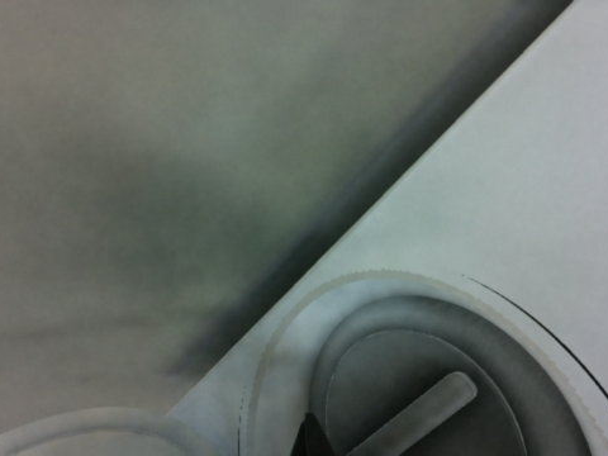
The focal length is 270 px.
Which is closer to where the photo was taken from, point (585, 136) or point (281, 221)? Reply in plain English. Point (585, 136), it seems.
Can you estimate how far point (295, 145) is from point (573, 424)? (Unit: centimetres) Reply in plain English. Approximately 12.5 centimeters.
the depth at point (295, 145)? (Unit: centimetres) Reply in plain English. Approximately 10.5 centimeters.
